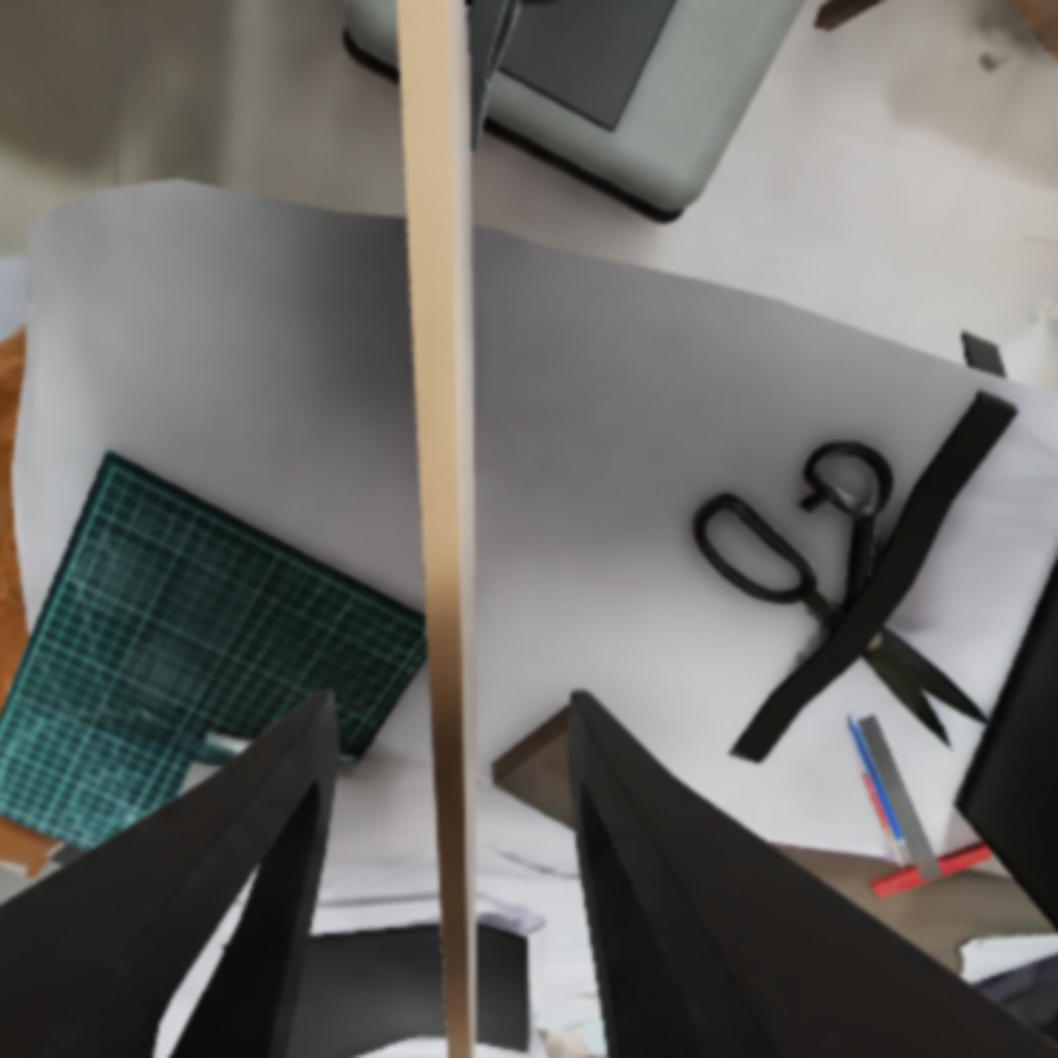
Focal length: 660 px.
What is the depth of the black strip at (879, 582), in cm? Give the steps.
Physical span ≈ 26.3 cm
Edge pixels: (756, 762), (1005, 400)
Span in the image = √((1005 − 756)² + (762 − 400)²) = 439 px
Depth = focal length × physical span / span in the image = 660 × 26.3 / 439 = 39.5 cm
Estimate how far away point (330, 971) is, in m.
0.46
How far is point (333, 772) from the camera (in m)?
0.11
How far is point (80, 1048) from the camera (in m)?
0.05
